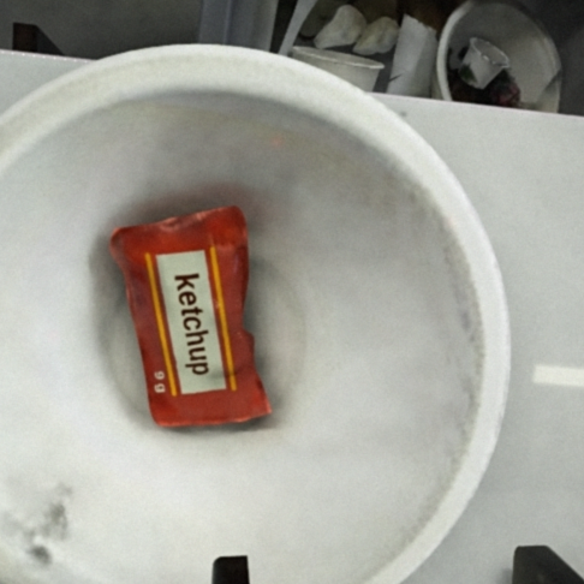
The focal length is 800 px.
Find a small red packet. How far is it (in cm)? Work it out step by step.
Pixel: (220, 385)
Endpoints: (174, 217), (213, 423)
Apparent span = sqrt((213 - 174)**2 + (423 - 217)**2) = 210 px
True span ~ 6.7 cm
Depth = focal length * true span / apparent span = 800 * 6.7 / 210 = 25.5 cm
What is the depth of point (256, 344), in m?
0.26
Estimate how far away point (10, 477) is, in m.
0.22
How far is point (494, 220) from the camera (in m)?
0.26
